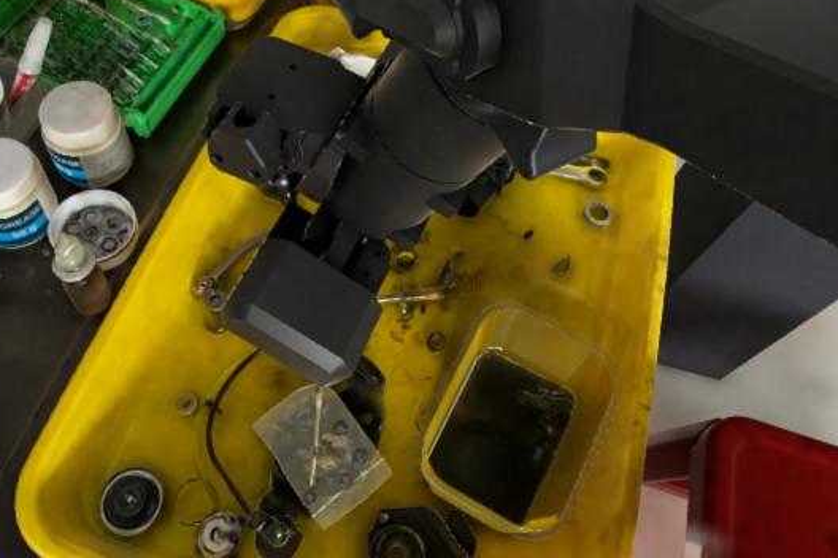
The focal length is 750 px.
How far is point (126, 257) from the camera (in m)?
0.450
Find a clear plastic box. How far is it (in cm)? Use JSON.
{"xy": [484, 420], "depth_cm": 41.1}
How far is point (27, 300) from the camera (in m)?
0.434
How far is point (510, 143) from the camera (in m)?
0.255
